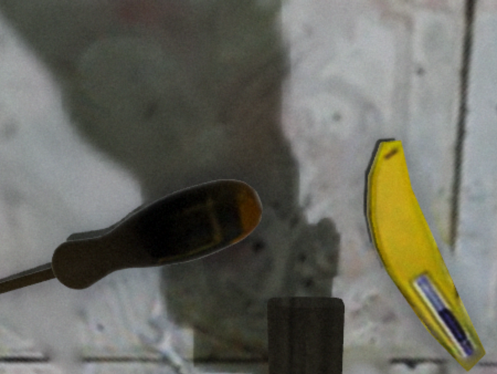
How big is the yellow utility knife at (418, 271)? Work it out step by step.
Real size ≈ 11.8 cm
Edge pixels: (374, 160), (452, 357)
Size in pixels = sqrt((452 - 374)^2 + (357 - 160)^2) = 212 px
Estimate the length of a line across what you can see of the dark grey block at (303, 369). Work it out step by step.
Real size ≈ 3.0 cm
Edge pixels: (268, 369), (342, 369)
Size in pixels = 342 - 268 = 74 px
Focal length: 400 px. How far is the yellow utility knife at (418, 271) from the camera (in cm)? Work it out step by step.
Depth = focal length * real size / size in pixels = 400 * 11.8 / 212 = 22.3 cm
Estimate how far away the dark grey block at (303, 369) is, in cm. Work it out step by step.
Depth = focal length * real size / size in pixels = 400 * 3.0 / 74 = 16.2 cm
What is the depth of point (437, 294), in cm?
21.5
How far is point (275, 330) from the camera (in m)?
0.157
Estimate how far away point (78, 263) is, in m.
0.200
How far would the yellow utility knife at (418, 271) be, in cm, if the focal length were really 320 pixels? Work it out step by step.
Depth = focal length * real size / size in pixels = 320 * 11.8 / 212 = 17.8 cm
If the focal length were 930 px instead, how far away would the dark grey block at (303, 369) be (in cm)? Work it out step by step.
Depth = focal length * real size / size in pixels = 930 * 3.0 / 74 = 37.7 cm
